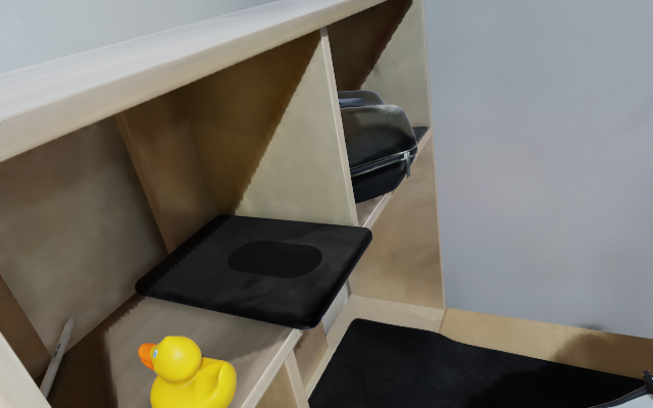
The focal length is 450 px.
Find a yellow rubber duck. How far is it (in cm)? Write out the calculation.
Position in the image: (183, 361)
Edge pixels: (155, 371), (235, 371)
Span in pixels = 235 - 155 = 80 px
Physical span ≈ 6.3 cm
Distance from the camera = focal length · physical span / span in pixels = 450 · 6.3 / 80 = 35.4 cm
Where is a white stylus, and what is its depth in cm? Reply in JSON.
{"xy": [45, 391], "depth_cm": 41.8}
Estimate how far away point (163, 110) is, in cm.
57.4
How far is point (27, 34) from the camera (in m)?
0.475
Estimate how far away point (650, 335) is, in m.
1.300
